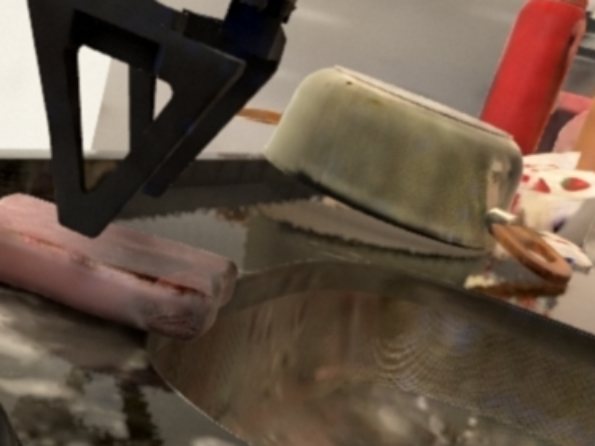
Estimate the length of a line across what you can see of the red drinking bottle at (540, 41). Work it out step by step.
True size: about 7.7 cm
Edge pixels: (512, 30), (573, 55)
Size in pixels = sqrt((573 - 512)^2 + (55 - 30)^2) = 66 px
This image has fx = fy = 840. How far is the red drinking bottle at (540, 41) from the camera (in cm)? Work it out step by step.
Distance from the camera = focal length * true size / size in pixels = 840 * 7.7 / 66 = 98.0 cm
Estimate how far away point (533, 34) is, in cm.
98.0
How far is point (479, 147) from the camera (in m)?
0.640
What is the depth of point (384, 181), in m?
0.641
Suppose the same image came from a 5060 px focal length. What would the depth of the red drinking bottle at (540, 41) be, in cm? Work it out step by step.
Distance from the camera = focal length * true size / size in pixels = 5060 * 7.7 / 66 = 590.3 cm
